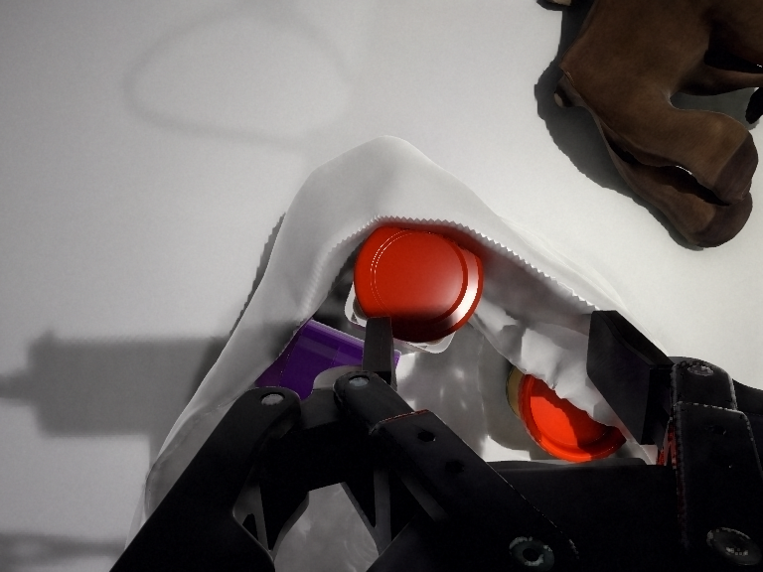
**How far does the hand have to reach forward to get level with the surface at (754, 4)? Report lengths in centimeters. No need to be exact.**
Roughly 10 cm.

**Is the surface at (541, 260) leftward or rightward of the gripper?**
Right.

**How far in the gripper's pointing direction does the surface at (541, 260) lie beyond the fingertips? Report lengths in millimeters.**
Roughly 8 mm.

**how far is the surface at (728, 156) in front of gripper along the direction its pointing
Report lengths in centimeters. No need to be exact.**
Roughly 10 cm.

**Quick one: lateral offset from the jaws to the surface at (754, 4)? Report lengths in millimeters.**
Right by 126 mm.

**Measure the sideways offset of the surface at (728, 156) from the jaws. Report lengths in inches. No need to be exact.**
Right by 5 in.

